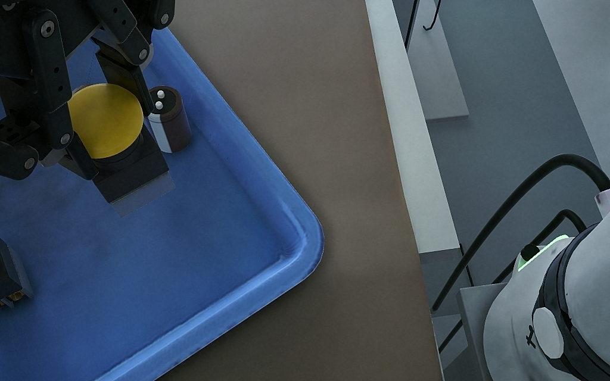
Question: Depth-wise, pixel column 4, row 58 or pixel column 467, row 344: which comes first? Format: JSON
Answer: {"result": "pixel column 4, row 58"}

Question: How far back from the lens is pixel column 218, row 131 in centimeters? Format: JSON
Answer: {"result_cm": 46.9}

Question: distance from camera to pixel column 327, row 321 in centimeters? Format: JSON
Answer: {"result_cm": 42.1}

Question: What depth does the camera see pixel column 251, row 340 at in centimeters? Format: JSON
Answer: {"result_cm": 41.5}

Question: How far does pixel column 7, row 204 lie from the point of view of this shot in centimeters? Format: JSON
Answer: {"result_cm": 45.5}

